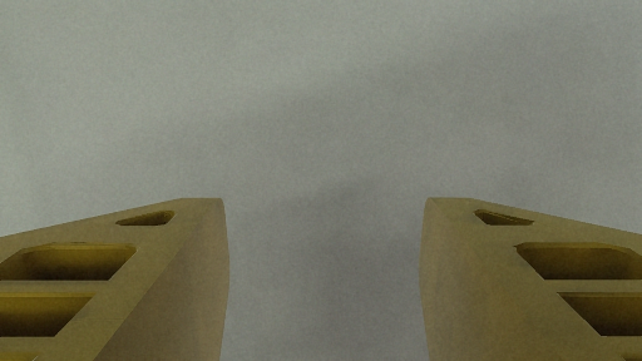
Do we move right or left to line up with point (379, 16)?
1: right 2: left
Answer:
1
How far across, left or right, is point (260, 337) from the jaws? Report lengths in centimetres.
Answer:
1.7 cm to the left
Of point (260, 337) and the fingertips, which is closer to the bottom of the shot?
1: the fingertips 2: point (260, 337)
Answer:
2
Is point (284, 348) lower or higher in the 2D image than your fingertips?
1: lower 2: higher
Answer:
1
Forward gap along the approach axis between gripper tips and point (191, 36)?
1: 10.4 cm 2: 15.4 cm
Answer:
1
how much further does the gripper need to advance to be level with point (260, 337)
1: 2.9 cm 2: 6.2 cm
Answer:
2
